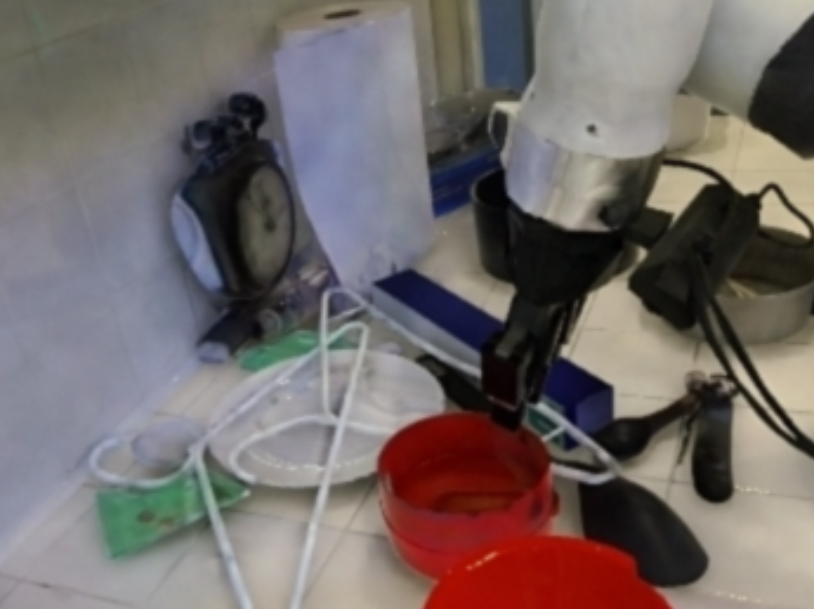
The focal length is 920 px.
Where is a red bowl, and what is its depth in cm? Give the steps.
Position in the image: (499, 480)
Endpoints: (384, 519), (548, 451)
Span in the image = √((548 - 384)² + (519 - 451)²) = 178 px
Physical span ≈ 12.3 cm
Depth = focal length × physical span / span in the image = 920 × 12.3 / 178 = 63.6 cm
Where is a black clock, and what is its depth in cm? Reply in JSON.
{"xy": [218, 230], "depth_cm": 89.5}
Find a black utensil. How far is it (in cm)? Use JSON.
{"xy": [713, 430], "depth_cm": 72.2}
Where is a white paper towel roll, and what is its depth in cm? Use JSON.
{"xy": [366, 171], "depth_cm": 101.8}
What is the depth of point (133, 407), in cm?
87.7
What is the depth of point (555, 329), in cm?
60.1
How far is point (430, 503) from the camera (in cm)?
65.9
